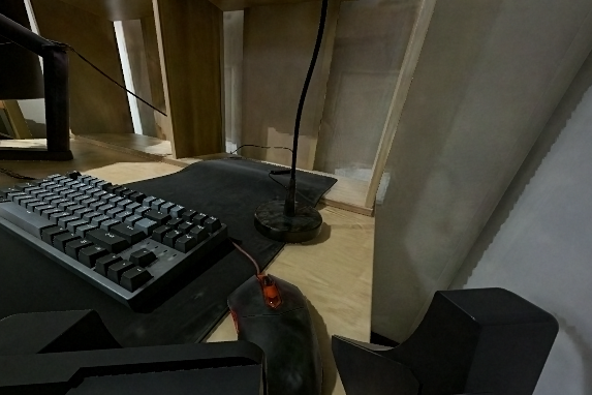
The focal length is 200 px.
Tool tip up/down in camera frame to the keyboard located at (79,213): up
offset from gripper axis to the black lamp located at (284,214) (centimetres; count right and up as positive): (1, 3)
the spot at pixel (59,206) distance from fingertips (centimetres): 35
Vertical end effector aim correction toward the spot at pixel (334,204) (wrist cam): up
